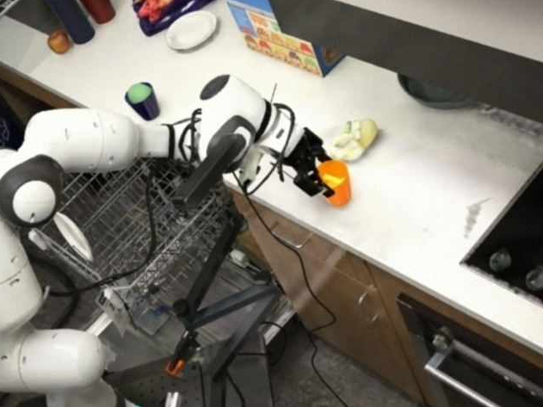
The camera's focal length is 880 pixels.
Prompt: How far back from the lens is the blue cup @ (149, 106)? Round it.
Response: 224 centimetres.

Prompt: Report the depth value at the point at (24, 15). Round it.
Response: 300 centimetres.

Prompt: Need the closer of the small white plate @ (197, 24) and the point at (416, 197) to the camera.
Response: The point at (416, 197).

Prompt: Depth estimate for the apple @ (57, 40), please. Round it.
Response: 258 centimetres.

Prompt: What distance separates the point at (41, 133) from the camera? Round it.
Response: 143 centimetres.

Prompt: For this image, determine the depth of the point at (73, 393). Round it.
Response: 154 centimetres.

Prompt: Can you estimate how far the apple @ (57, 40) is from the blue cup @ (149, 106)? Round it.
Response: 51 centimetres.

Prompt: What's the camera-distance offset of the point at (371, 404) beyond the point at (448, 77)? Round it.
Response: 137 centimetres.

